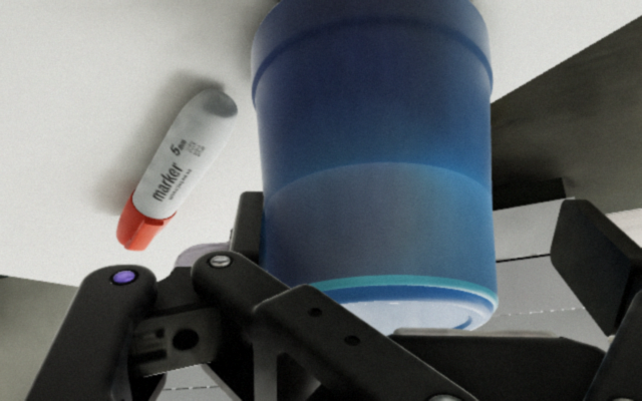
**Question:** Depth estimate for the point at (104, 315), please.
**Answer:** 9.4 centimeters

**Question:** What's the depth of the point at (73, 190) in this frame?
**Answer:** 25.9 centimeters

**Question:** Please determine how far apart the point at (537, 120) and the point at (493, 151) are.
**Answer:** 16.1 centimeters

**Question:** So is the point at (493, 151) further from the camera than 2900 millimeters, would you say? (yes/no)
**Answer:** no

